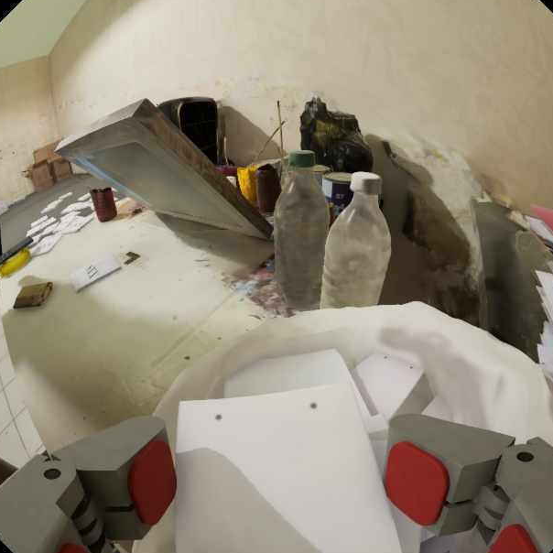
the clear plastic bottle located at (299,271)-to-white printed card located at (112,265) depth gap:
16 cm
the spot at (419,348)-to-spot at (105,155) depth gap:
17 cm
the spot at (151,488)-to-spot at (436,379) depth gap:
12 cm
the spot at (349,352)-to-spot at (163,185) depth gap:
18 cm
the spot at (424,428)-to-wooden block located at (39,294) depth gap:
33 cm
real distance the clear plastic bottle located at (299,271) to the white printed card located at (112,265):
42 cm
